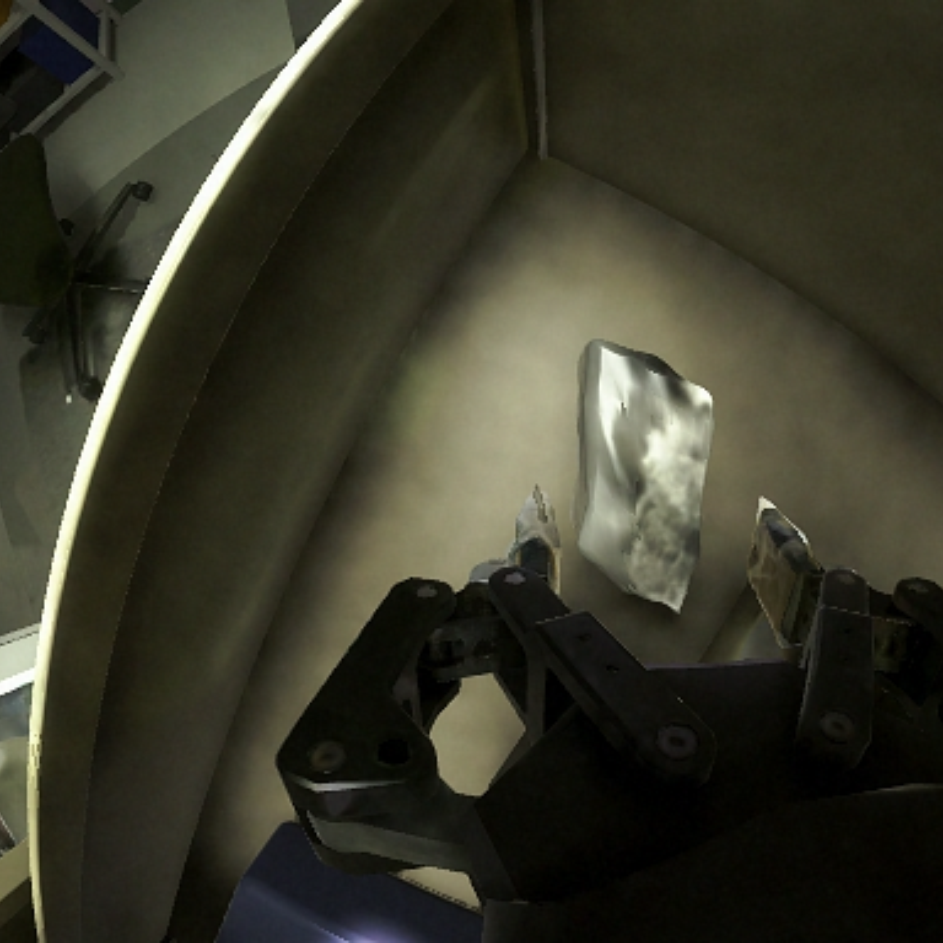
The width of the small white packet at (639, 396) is four centimetres.
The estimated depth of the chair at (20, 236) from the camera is eighty-three centimetres.
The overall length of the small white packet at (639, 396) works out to eight centimetres.
